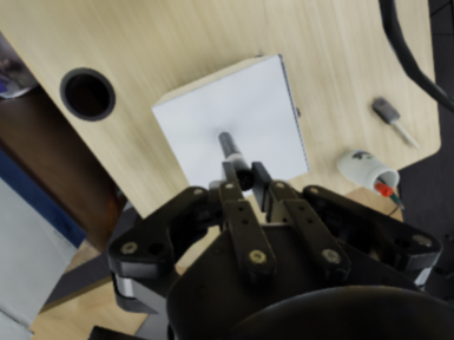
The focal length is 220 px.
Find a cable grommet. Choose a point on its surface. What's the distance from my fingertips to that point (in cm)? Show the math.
Where the fingertips would meet: at (241, 173), depth ≈ 17.6 cm
Cable grommet: at (72, 106), depth ≈ 40.6 cm
Forward = object depth − fingertip depth = 40.6 − 17.6 = 23.0 cm
Right of the fingertips ≈ -28.0 cm
Down from the fingertips ≈ -10.0 cm
Straight-line distance = √(forward² + right² + down²) = √(23.0² + (-28.0)² + (-10.0)²) = 37.6 cm
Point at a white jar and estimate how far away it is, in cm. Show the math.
Pixel: (362, 175)
Edge pixels: (360, 185), (374, 157)
Span in the image = √((374 − 360)² + (185 − 157)²) = 31 px
Real span ≈ 6.1 cm
Distance from the camera = focal length × real span / span in the image = 220 × 6.1 / 31 = 43.3 cm
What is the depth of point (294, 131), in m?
0.290
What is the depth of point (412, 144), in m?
0.496
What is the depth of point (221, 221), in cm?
12.8
